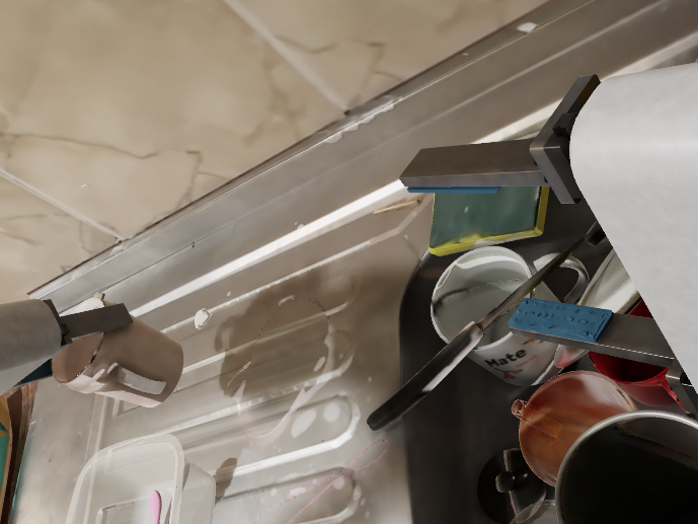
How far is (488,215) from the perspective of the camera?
626 millimetres

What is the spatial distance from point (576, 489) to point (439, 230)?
0.844 feet

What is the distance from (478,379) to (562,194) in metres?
0.47

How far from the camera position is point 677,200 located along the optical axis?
0.22m

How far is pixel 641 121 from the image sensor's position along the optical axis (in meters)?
0.22

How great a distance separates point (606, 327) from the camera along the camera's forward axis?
347 mm

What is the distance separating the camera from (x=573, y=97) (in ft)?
0.83

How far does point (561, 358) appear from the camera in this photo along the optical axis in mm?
558

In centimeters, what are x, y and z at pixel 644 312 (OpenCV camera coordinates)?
(23.1, 4.0, 58.6)

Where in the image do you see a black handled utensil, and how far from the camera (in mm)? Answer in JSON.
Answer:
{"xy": [378, 419], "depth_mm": 611}

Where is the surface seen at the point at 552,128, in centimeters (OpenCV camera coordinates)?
(6.5, -4.3, 24.2)

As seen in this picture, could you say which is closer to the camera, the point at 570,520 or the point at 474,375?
the point at 570,520

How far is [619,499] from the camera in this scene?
19.85 inches

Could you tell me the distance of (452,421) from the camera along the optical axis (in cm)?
67.3

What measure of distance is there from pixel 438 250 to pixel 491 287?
0.07m

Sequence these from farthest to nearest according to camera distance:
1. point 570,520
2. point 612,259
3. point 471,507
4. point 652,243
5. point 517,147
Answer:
point 471,507, point 612,259, point 570,520, point 517,147, point 652,243

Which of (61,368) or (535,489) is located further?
(61,368)

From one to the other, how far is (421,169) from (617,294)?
0.24 m
